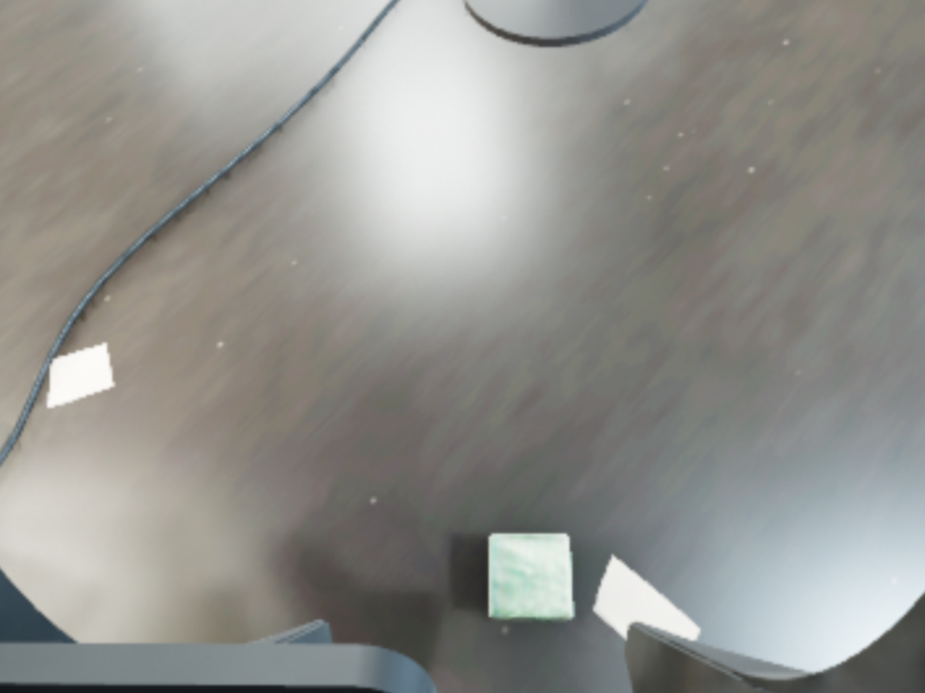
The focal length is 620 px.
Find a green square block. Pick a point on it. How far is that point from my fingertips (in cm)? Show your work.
Where the fingertips would meet: pixel (477, 636), depth ≈ 15.5 cm
Green square block: pixel (544, 558), depth ≈ 22.5 cm
Forward = object depth - fingertip depth = 22.5 - 15.5 = 7.0 cm
Right of the fingertips ≈ 2.5 cm
Down from the fingertips ≈ 0.1 cm
Total distance = √(forward² + right² + down²) = √(7.0² + 2.5² + 0.1²) = 7.4 cm
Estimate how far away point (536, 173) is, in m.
0.329
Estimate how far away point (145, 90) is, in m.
0.384
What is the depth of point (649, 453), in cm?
26.6
